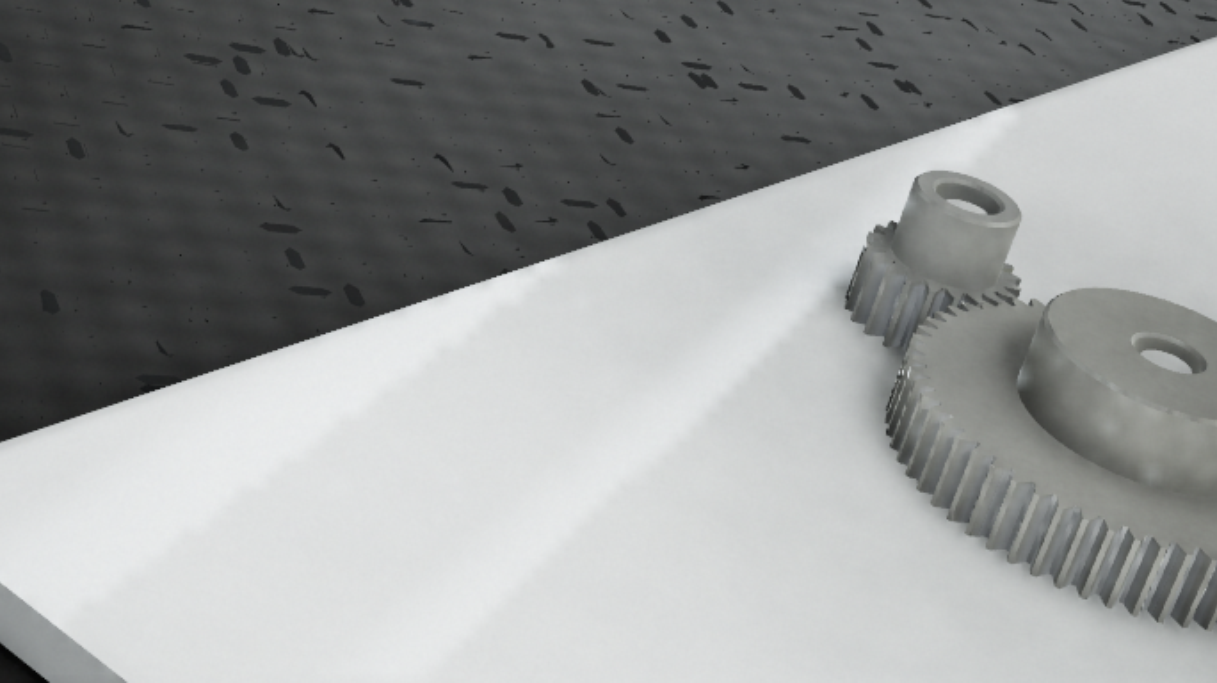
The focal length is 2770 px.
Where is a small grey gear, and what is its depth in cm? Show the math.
Pixel: (936, 251)
Opposite edges: (881, 335), (1005, 193)
Size in the image = √((1005 - 881)² + (335 - 193)²) = 189 px
Real size ≈ 2.6 cm
Depth = focal length × real size / size in the image = 2770 × 2.6 / 189 = 38.1 cm
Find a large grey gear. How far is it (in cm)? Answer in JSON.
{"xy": [1130, 484], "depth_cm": 34.3}
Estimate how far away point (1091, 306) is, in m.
0.361
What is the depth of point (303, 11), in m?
0.446
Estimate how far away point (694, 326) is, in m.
0.371
